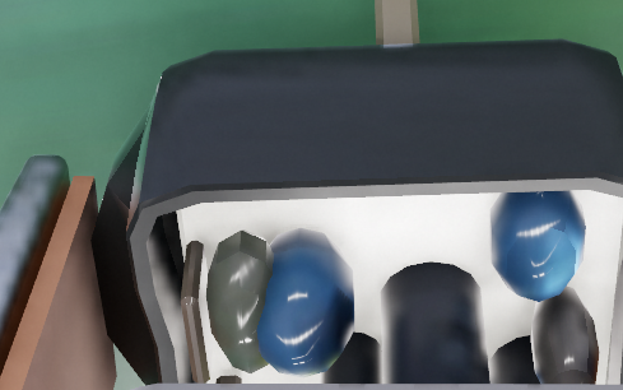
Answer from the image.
1. How far would I have to move to get from the point at (214, 79) to the point at (82, 351) in a straight line? Give it in cm. Digits only.
3
2. distance the point at (459, 142) and the point at (256, 240)
Give it in cm. Digits only.
2
3. Need depth of the point at (256, 240) from the camera. Give it in cm. Digits only.
12
4. Which is further off, the point at (214, 79) or the point at (441, 386)?
point at (214, 79)
5. i need the depth for the point at (459, 142)
Give it in cm. Digits only.
12
